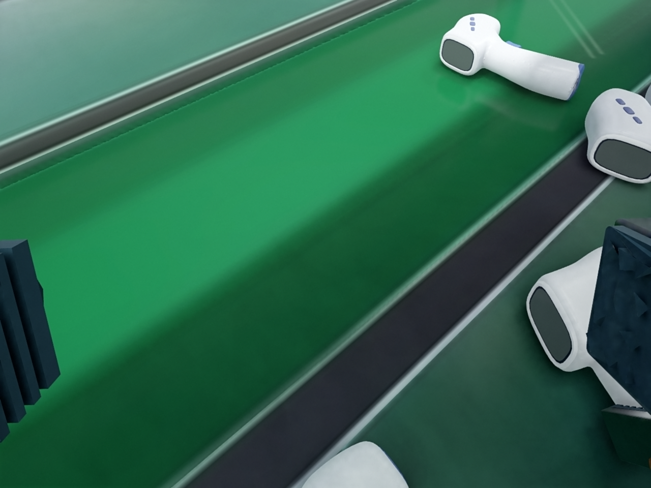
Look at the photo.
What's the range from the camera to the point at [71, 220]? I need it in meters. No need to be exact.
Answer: 0.37 m
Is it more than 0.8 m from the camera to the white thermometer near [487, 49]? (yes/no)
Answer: no
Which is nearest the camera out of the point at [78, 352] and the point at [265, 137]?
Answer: the point at [78, 352]
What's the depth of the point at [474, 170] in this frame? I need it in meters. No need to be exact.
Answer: 0.40 m
